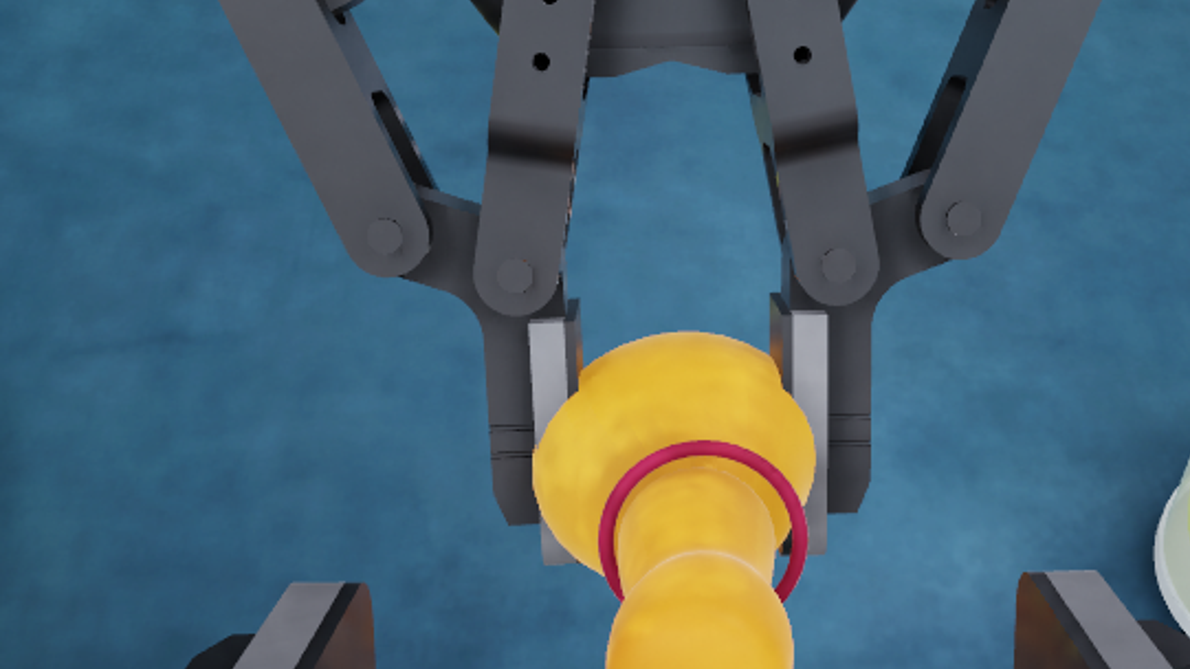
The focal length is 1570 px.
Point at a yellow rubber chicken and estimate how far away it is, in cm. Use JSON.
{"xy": [619, 465], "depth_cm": 21.3}
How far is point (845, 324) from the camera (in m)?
0.231
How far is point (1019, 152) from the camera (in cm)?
22.3
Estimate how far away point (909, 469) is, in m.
0.493
